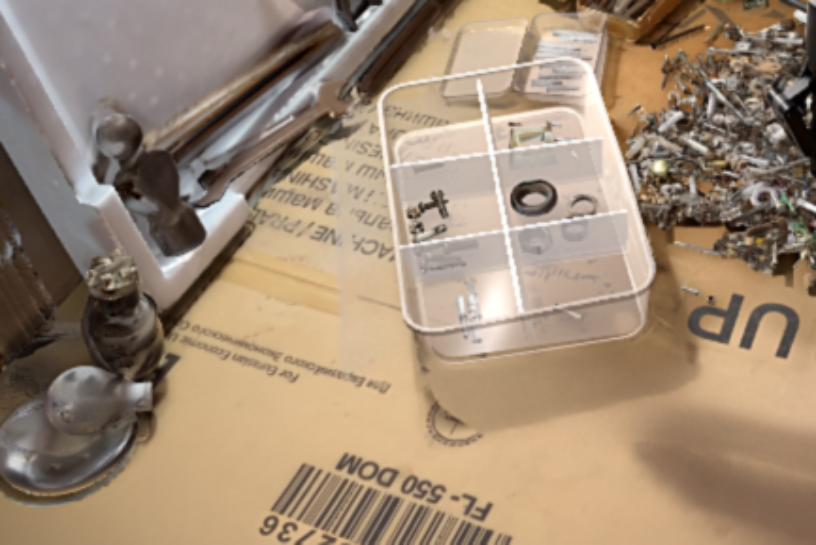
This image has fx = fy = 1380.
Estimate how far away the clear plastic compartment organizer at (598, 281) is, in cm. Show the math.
True span ≈ 19.5 cm
Edge pixels: (392, 229), (632, 191)
Span in the image = sqrt((632 - 392)^2 + (229 - 191)^2) = 243 px
Distance = focal length * true span / span in the image = 1380 * 19.5 / 243 = 110.7 cm
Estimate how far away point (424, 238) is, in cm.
113.7
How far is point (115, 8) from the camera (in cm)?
107.3
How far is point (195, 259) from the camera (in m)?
1.11
